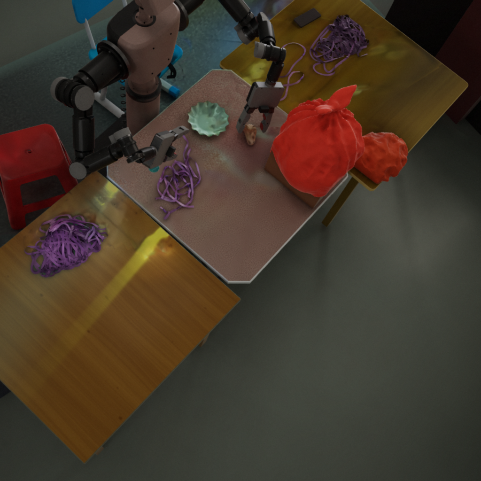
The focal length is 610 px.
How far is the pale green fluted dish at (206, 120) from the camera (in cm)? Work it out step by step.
Real span ≈ 18.6 cm
Opposite edges: (187, 119), (227, 117)
Span in pixels = √((227 − 187)² + (119 − 117)²) = 40 px
Distance from the camera = focal length × real span ÷ span in pixels = 610 × 18.6 ÷ 40 = 283.6 cm
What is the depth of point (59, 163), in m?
2.979
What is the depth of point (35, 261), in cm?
246.6
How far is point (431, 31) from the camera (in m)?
3.882
